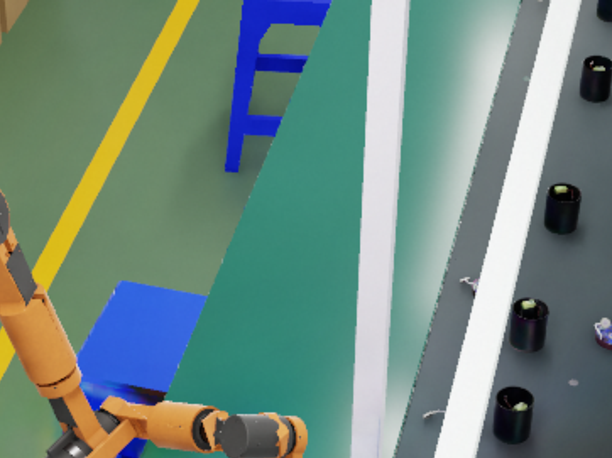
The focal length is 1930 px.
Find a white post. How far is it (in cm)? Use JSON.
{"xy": [394, 36], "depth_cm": 235.9}
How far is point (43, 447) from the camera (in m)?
4.230
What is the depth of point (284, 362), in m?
3.209
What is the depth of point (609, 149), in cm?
370.1
